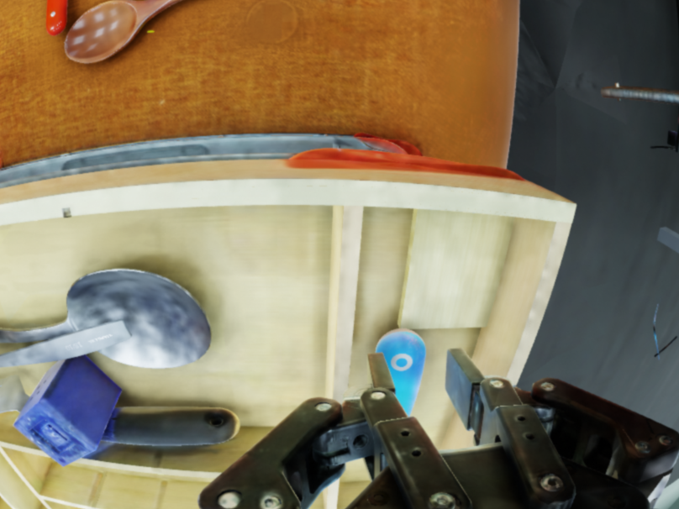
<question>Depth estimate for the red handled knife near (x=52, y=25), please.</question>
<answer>17.1 cm</answer>
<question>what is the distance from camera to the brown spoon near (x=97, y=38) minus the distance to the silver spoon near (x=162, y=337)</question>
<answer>3.3 cm</answer>
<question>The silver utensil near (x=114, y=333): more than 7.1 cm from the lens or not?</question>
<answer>yes</answer>
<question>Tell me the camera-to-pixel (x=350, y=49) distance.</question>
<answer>22.8 cm</answer>
